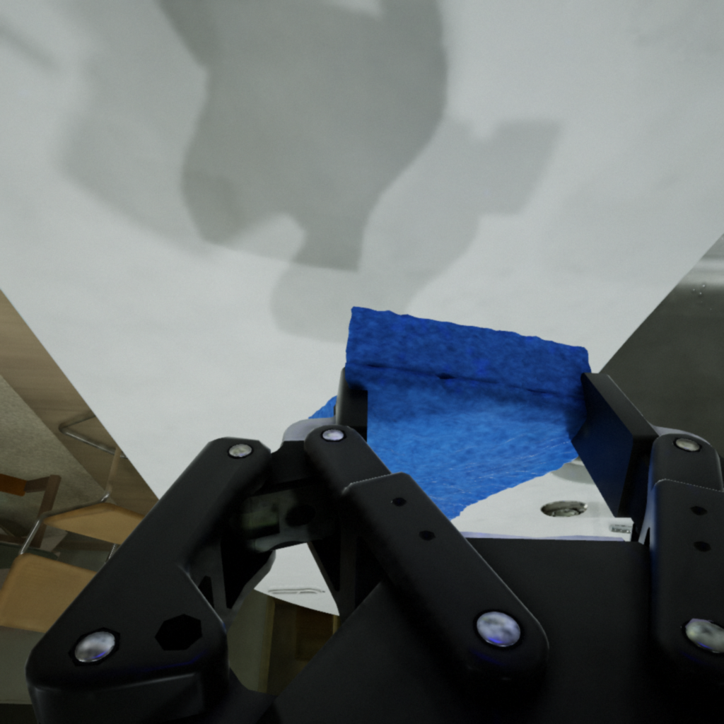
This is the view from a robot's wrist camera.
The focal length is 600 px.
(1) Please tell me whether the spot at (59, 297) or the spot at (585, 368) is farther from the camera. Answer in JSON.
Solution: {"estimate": "spot at (59, 297)"}
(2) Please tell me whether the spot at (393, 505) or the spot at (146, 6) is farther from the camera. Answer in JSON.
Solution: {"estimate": "spot at (146, 6)"}
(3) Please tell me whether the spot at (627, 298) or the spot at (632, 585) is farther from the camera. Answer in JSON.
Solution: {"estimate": "spot at (627, 298)"}
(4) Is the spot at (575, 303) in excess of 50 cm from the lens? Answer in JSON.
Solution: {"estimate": false}
